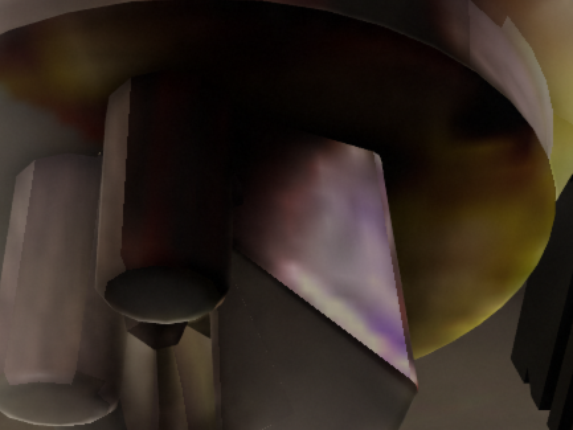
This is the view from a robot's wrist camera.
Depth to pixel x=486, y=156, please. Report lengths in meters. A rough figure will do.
About 0.05 m.
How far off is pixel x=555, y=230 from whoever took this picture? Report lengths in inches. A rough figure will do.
About 3 in.
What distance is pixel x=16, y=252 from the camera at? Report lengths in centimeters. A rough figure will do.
About 5 cm.
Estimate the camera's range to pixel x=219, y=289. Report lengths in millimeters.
About 40 mm.
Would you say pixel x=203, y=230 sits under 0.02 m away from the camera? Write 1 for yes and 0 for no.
0
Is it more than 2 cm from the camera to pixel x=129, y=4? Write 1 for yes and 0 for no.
1
